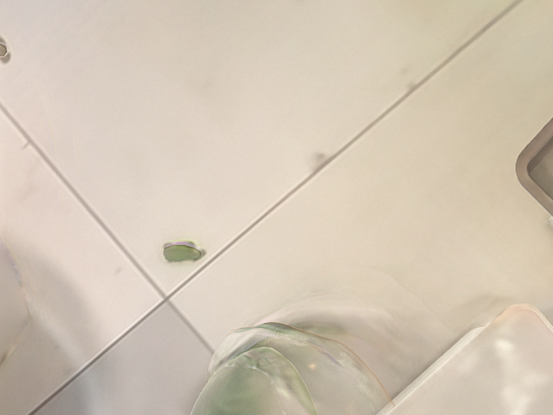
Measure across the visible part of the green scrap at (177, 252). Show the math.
Actual span ≈ 4.5 cm
Edge pixels: (163, 252), (200, 252)
Span in the image = 200 − 163 = 37 px
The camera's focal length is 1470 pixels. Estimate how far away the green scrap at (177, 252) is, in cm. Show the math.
Depth = focal length × actual span ÷ span in the image = 1470 × 4.5 ÷ 37 = 178.8 cm
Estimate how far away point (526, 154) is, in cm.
169.7
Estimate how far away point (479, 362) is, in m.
1.678
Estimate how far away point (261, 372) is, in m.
1.679
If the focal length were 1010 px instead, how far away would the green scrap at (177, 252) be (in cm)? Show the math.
Depth = focal length × actual span ÷ span in the image = 1010 × 4.5 ÷ 37 = 122.8 cm
